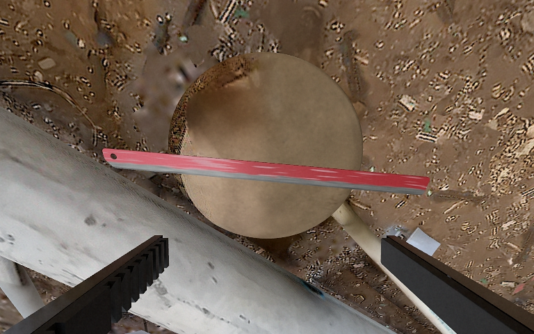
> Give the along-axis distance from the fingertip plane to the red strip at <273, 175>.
3.7 in
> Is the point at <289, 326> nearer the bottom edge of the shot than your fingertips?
yes
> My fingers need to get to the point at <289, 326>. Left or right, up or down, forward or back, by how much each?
right by 0.9 in, down by 6.0 in and forward by 5.3 in
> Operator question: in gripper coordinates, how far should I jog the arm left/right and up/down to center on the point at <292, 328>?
right by 1.0 in and down by 6.1 in
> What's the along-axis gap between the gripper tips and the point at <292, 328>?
5.3 in
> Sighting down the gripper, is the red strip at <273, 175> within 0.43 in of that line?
no
